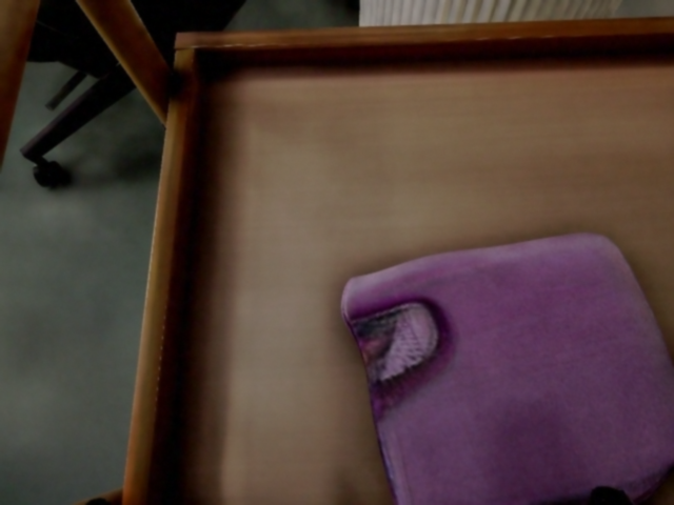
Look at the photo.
camera distance: the surface at (601, 57) less than the surface at (585, 419)? (yes/no)
no

The surface at (205, 299) — depth?
24.5 cm

Find the distance between the surface at (585, 419) and the surface at (233, 135).
23.2 cm

Need the closer of the surface at (342, 3) and the surface at (462, 220) to the camera.
the surface at (462, 220)

From the camera, how far is the surface at (233, 135)?
27.5 cm

In this picture, how far from the camera is the surface at (611, 152)?
26.1 cm

